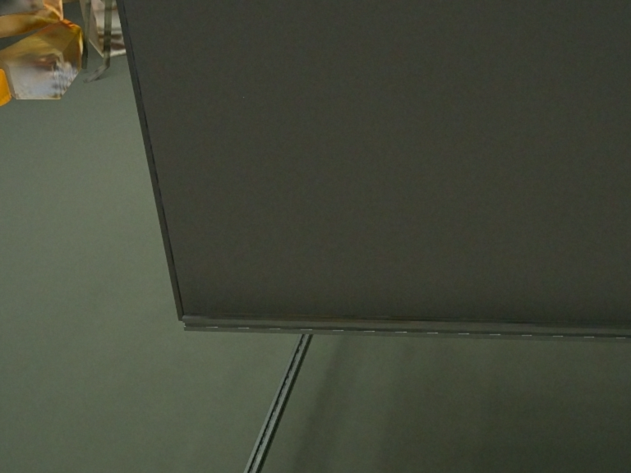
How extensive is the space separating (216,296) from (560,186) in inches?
26.97

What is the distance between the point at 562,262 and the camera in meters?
2.020

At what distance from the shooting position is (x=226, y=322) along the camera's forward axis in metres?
2.204

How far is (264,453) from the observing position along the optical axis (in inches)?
107.77

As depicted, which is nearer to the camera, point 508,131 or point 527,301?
point 508,131

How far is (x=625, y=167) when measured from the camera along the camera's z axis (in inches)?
75.23

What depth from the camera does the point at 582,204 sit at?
77.14 inches

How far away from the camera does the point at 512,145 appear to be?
193.3cm

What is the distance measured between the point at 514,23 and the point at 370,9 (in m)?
0.232

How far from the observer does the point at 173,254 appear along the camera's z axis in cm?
218.1

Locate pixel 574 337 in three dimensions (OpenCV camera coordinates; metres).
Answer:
(0.462, 0.179, 2.056)

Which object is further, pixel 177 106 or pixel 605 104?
pixel 177 106

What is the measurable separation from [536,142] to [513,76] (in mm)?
122

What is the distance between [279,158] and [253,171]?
5.8cm

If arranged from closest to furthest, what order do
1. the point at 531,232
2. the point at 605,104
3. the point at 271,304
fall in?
the point at 605,104, the point at 531,232, the point at 271,304

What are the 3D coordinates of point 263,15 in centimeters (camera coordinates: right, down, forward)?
(-8.6, -36.6, 191.0)

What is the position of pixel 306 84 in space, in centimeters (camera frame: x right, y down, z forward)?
(-1.6, -25.7, 195.5)

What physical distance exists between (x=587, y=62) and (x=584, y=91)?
0.161 feet

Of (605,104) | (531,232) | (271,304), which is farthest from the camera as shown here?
(271,304)

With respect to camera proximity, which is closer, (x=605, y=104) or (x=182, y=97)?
(x=605, y=104)

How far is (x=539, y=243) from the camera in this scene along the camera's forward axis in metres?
2.011

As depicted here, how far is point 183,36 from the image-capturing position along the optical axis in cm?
195.8

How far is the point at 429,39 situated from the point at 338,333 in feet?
1.953
